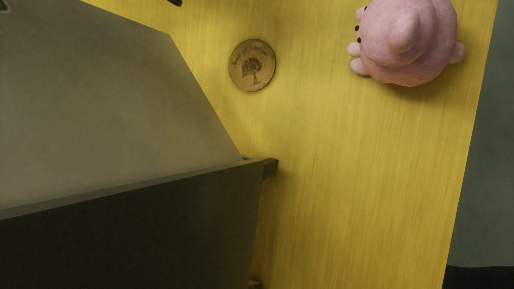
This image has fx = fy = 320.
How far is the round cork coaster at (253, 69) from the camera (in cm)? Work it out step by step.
Actual size ≈ 10.2 cm
Edges: (252, 38), (252, 91)
Apparent size = 91 - 38 = 53 px
Distance from the camera = focal length · actual size / apparent size = 320 · 10.2 / 53 = 61.6 cm
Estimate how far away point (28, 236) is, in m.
0.193
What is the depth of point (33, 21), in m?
0.315
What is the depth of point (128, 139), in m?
0.326
